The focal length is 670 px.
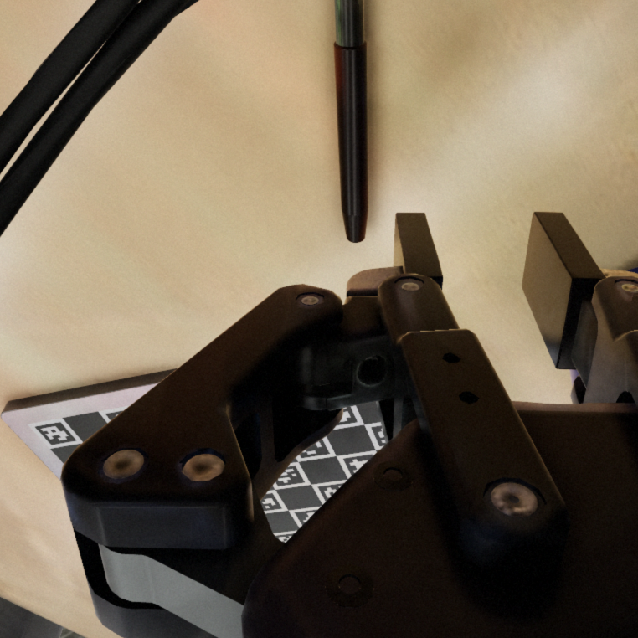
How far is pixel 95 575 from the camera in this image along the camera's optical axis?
9.5 cm

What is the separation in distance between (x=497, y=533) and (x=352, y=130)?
0.164 metres

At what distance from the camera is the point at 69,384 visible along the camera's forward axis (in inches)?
12.71

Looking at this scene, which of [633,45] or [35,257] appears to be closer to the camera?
[633,45]

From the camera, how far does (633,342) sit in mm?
101

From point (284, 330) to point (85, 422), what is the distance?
248mm

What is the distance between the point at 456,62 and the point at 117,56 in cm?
13.5

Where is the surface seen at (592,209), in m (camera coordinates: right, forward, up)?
(0.098, 0.238, 0.039)

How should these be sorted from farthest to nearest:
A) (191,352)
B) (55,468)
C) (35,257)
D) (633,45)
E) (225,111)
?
1. (55,468)
2. (191,352)
3. (35,257)
4. (225,111)
5. (633,45)

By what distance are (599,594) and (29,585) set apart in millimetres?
481

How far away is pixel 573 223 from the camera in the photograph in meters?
0.242

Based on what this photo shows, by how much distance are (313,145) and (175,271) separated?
0.081m

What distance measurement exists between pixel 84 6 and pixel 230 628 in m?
0.188

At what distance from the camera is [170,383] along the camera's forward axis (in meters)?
0.101

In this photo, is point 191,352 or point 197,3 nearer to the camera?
point 197,3

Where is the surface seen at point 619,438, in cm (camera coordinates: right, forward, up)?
(4.1, 9.2, -1.6)

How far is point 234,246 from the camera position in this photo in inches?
10.24

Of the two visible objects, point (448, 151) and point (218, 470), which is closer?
point (218, 470)

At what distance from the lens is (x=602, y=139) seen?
21.9cm

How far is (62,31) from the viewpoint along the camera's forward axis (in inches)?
8.16

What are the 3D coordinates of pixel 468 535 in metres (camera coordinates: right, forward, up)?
(0.016, 0.073, -0.023)

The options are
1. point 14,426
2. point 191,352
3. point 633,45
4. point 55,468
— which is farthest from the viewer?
point 55,468

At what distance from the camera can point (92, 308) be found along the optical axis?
288mm
